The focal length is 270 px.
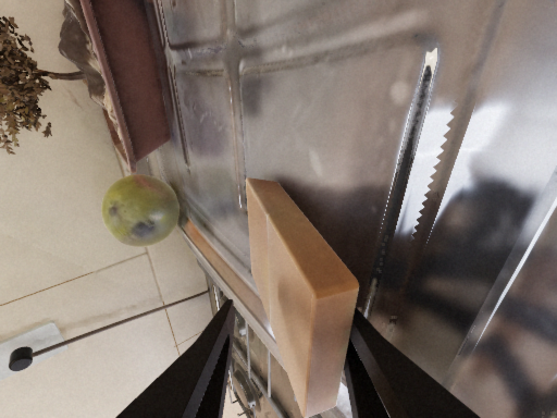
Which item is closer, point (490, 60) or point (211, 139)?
point (490, 60)

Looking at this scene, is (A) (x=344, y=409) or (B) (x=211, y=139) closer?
(A) (x=344, y=409)

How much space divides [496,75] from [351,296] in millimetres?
78

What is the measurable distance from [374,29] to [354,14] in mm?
11

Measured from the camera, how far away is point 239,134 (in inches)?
7.70

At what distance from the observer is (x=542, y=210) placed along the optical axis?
7.4 cm

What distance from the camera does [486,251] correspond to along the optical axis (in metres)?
0.088

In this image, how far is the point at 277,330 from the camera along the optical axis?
0.155 metres

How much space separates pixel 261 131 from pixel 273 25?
0.181 ft

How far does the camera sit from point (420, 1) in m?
0.084

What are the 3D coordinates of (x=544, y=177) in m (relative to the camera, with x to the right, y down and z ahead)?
(0.070, -0.008, 0.072)

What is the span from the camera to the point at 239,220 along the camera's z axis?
0.237 m

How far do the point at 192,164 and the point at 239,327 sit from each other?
0.301m

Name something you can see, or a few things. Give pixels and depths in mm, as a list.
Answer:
- brown planter [119, 86]: 281 mm
- light brown block [316, 334]: 101 mm
- gas stove [257, 377]: 506 mm
- green fruit [138, 203]: 349 mm

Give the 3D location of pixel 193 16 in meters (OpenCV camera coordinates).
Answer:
(-0.061, -0.138, 0.197)

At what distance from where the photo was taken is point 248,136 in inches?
7.25

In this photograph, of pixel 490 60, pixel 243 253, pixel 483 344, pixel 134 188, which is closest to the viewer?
pixel 490 60

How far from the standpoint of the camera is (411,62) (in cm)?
8.9
